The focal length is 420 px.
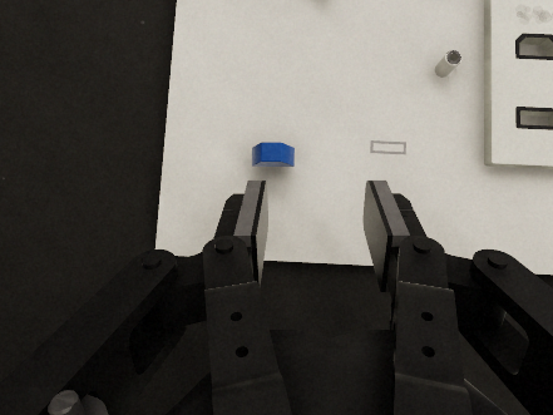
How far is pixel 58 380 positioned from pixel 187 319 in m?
0.038

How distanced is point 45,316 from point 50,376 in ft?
0.502

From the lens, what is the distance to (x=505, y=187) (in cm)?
20.2

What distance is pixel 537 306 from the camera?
95 mm

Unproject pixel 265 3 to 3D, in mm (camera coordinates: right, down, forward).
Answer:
(-6, -108, 213)

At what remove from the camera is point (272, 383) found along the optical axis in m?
0.073

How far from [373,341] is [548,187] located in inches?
6.44

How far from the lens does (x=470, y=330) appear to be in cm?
11.4

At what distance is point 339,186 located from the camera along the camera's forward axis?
0.678ft

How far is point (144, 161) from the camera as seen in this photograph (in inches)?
8.62

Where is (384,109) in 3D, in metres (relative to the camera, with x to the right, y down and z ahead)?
(0.055, -0.050, 0.207)

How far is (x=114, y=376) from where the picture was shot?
3.81 inches

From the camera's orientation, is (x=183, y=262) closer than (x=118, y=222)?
Yes

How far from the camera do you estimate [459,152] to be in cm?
20.4

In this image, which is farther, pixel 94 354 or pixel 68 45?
pixel 68 45

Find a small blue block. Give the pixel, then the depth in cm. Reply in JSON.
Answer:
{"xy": [284, 152], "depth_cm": 18.6}

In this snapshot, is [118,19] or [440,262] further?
[118,19]

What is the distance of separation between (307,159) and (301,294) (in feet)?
0.221
